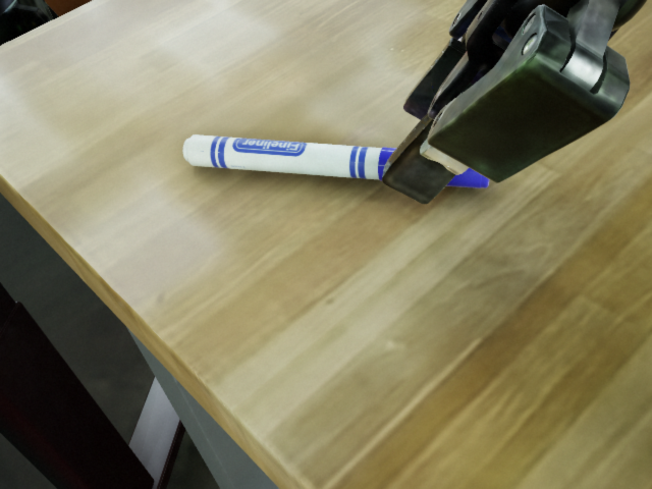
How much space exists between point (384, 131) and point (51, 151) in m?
0.17

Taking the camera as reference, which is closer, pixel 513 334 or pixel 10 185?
pixel 513 334

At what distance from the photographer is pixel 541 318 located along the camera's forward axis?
23.5 cm

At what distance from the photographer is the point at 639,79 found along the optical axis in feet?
1.05

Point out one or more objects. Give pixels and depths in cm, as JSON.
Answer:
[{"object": "white marker", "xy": [196, 147], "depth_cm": 30.7}]

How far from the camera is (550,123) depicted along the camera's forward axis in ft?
0.58

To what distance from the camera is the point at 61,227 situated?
30.2 centimetres

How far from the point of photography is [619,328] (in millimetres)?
228

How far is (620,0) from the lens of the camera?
0.17 metres

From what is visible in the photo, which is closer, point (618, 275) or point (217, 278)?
point (618, 275)

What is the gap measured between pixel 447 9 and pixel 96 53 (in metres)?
0.21

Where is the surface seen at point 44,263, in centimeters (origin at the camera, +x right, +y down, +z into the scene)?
(-57.8, 3.9, 139.5)

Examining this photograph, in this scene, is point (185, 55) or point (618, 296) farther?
point (185, 55)

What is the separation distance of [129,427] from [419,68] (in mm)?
922

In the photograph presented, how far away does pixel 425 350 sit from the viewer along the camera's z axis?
0.763 ft

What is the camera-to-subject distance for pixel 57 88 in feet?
1.26

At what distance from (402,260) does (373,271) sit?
12 mm

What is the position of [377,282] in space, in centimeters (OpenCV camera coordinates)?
(1.9, 1.4, 25.6)
